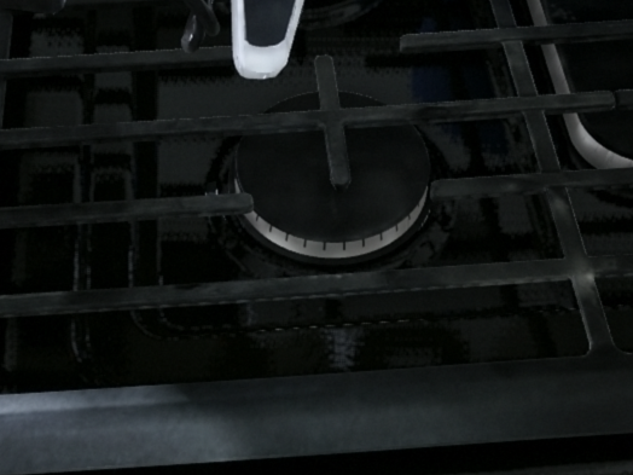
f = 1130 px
1. What's the depth to the spot at (143, 17), in inches? Digits only.
27.3
2. please estimate depth for the spot at (377, 383)
(Unit: inches) Digits only.
19.2
3. Who's closer to the camera, the spot at (208, 456) or the spot at (405, 293)?
spot at (208, 456)
4. depth of the spot at (249, 308)
(Unit: inches) Digits only.
22.9
5. Tell me how far into the scene the spot at (276, 355) sits, measured from the camera. (Unit: inches) Digits only.
21.6
